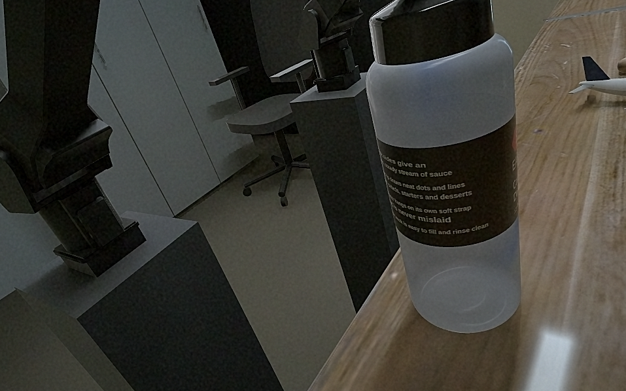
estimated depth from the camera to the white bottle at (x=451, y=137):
0.155 m.
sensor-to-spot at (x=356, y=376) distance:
0.209 m.
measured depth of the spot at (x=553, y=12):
0.772 m.
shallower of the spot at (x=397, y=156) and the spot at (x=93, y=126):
The spot at (x=397, y=156).
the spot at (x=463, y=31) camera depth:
0.143 m.
